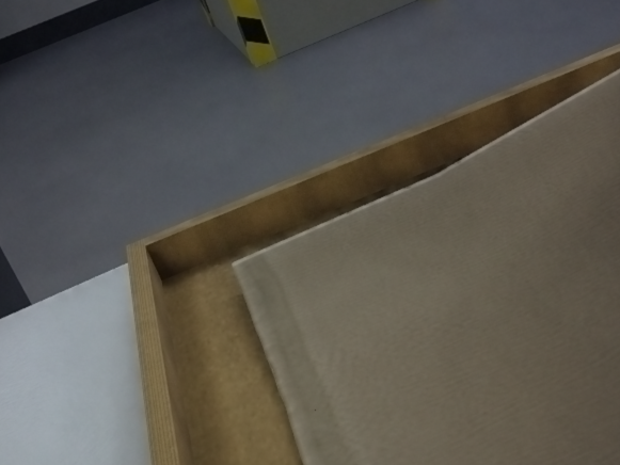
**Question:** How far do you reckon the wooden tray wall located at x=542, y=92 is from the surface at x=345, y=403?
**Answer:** 19.0 centimeters

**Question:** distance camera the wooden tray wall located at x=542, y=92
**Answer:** 43.9 centimeters

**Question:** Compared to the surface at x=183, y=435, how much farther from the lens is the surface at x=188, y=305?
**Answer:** 9.2 centimeters

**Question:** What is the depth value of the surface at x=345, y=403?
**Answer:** 30.8 centimeters

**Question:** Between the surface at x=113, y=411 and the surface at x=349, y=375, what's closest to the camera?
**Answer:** the surface at x=349, y=375

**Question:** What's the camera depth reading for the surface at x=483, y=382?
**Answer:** 29.4 centimeters

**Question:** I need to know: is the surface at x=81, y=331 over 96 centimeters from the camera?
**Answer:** no

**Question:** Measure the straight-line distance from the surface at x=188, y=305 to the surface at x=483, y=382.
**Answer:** 14.9 centimeters

